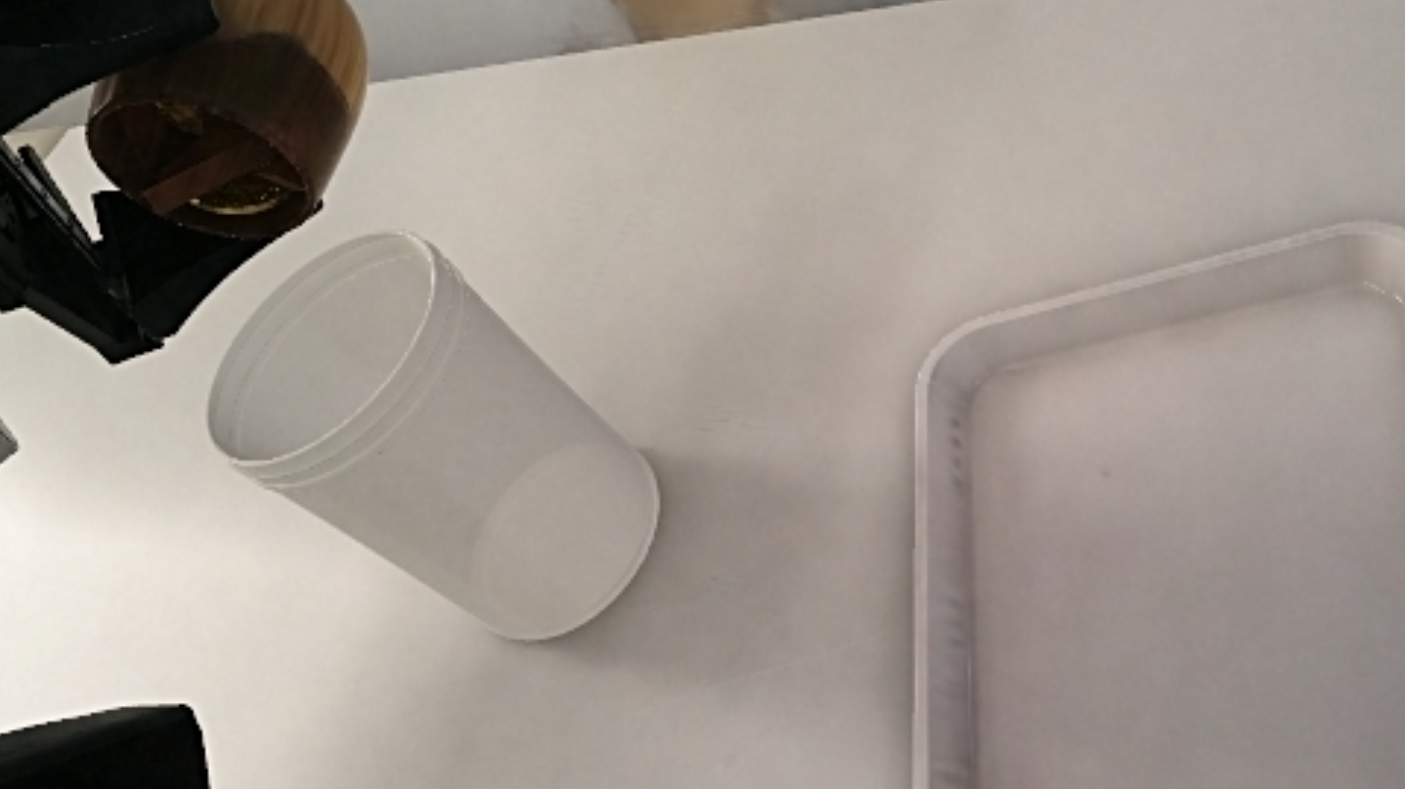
For a two-finger grasp, how wide is the plastic cup at x=561, y=523? Answer in a sentence.
It measures about 8.8 centimetres.
how long is the plastic cup at x=561, y=523 actually, not in the image
Answer in a sentence.
I'd say 16.6 centimetres.
